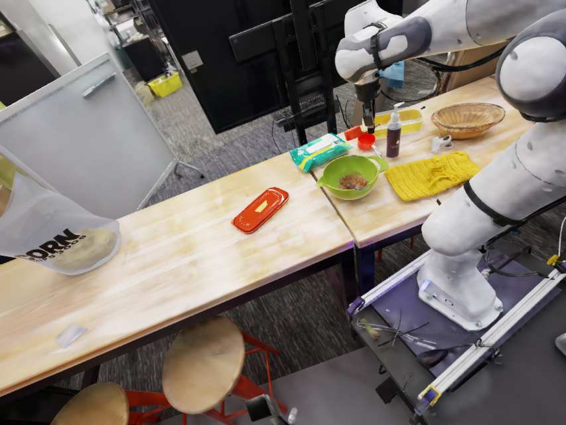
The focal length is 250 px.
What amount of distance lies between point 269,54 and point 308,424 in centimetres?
212.7

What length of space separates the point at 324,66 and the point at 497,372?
1.775 metres

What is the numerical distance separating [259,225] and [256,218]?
37 mm

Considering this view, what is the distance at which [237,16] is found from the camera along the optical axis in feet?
4.741

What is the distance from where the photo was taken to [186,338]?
1.038m

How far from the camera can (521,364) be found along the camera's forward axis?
633 millimetres

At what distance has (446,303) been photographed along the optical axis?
0.728 meters

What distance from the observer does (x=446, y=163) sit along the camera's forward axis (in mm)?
860

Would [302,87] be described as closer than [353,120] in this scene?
Yes

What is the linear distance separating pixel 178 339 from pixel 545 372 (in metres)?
1.171

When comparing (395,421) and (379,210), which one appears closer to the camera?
(379,210)

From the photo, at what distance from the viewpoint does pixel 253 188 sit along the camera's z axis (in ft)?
3.523

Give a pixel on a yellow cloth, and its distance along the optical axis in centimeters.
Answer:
(425, 178), 84.4 centimeters

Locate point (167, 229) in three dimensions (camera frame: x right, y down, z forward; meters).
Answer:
(-0.472, 0.069, 1.033)

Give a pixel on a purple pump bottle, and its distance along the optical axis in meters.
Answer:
[396, 131], 0.890 meters

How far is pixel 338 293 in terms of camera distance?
1355 millimetres

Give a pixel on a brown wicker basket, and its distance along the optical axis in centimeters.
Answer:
(478, 121), 96.3 centimeters

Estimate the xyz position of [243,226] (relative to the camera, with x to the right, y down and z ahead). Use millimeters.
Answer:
(-145, 52, 918)

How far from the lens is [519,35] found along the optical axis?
293mm

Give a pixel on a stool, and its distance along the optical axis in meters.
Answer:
(192, 384), 0.919 meters

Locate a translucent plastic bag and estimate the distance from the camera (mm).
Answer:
(53, 230), 842 mm

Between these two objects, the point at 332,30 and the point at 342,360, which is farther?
the point at 332,30
